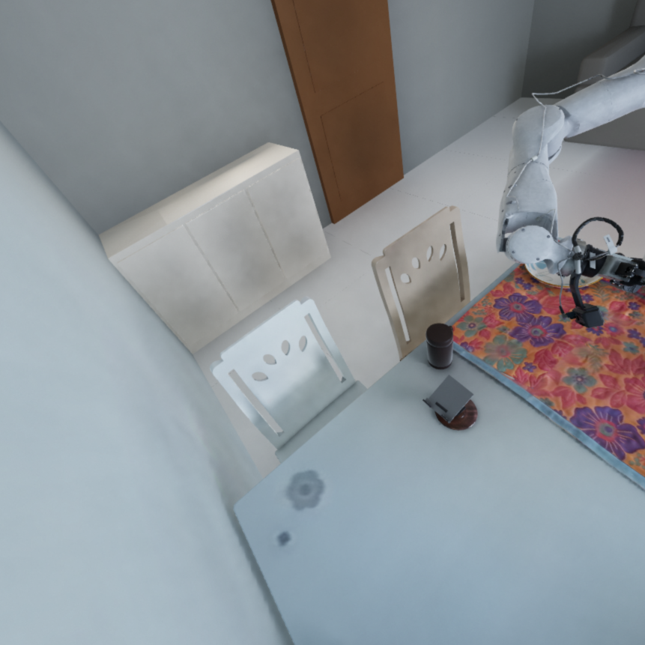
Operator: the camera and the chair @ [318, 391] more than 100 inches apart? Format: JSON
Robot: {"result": false}
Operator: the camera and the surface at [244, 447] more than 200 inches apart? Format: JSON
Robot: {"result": false}
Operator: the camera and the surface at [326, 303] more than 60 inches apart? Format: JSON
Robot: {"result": true}
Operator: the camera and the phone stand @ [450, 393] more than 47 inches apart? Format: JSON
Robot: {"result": false}
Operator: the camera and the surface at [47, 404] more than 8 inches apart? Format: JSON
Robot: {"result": true}
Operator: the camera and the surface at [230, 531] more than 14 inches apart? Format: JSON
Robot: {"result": true}
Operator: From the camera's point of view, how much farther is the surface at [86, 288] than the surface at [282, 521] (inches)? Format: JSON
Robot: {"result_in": 8.1}
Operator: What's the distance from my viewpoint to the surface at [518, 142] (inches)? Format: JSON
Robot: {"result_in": 30.6}
